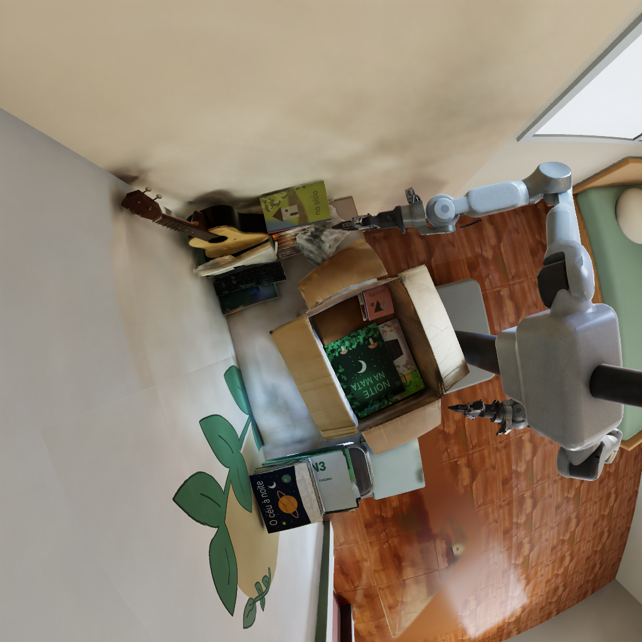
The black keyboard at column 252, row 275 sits 43.2 inches from the camera.
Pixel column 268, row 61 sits 15.8 inches from the camera.
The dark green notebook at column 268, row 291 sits 45.2 inches from the camera.
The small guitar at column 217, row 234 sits 33.9 inches from the camera.
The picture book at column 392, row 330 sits 44.6 inches from the camera.
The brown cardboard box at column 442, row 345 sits 39.2 inches from the camera.
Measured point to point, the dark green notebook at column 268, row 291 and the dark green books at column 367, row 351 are 16.3 inches apart.
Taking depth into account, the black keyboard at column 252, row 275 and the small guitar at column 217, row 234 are 10.1 inches apart.
